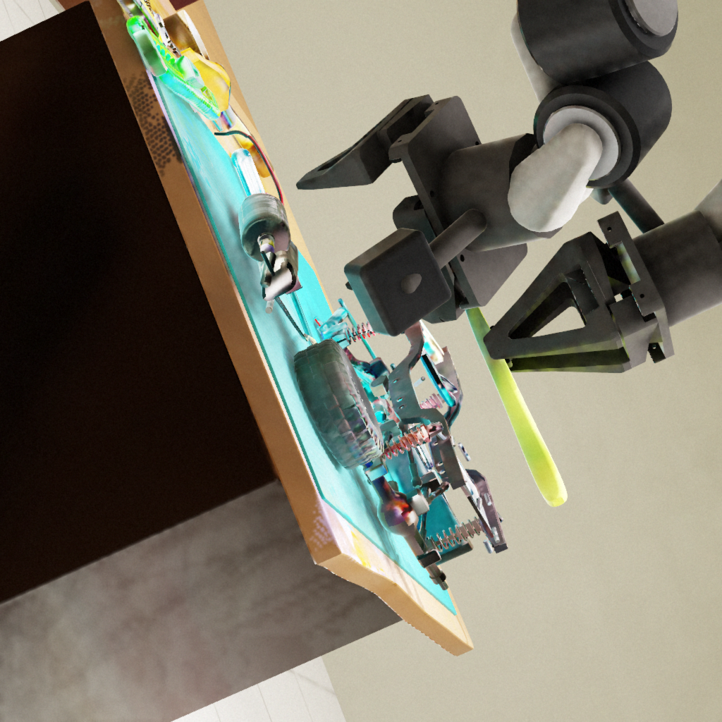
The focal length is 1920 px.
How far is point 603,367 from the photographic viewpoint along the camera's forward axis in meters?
1.146

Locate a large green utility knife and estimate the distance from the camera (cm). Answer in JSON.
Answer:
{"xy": [173, 75], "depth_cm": 111.0}

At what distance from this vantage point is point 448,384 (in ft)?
4.407

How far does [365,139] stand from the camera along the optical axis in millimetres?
1031

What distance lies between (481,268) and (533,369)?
12.2 centimetres

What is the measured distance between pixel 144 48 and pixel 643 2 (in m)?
0.308

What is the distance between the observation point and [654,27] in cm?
91.8

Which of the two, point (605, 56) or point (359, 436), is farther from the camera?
point (359, 436)

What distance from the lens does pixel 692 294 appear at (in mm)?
1110

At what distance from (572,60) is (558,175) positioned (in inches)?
2.34

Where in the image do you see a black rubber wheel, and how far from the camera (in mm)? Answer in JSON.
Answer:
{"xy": [344, 418], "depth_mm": 1088}

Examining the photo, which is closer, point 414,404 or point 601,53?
point 601,53

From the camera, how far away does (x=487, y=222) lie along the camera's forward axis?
3.324 ft

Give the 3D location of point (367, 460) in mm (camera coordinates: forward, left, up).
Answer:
(1114, -4, -58)

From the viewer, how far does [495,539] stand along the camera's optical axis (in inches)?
45.78

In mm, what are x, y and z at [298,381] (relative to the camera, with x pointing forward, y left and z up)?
(1099, 36, -12)

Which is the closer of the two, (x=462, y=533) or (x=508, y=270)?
(x=508, y=270)

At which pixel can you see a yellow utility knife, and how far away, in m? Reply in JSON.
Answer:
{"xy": [529, 431], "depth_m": 1.112}

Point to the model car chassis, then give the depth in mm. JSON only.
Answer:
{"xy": [398, 509], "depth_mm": 1176}

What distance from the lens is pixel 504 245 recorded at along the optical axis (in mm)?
1029

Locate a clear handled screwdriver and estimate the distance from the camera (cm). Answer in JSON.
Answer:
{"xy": [243, 166], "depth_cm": 127.9}

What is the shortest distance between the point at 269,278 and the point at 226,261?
50 mm

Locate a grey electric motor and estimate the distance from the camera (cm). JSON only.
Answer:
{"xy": [268, 223], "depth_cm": 112.5}
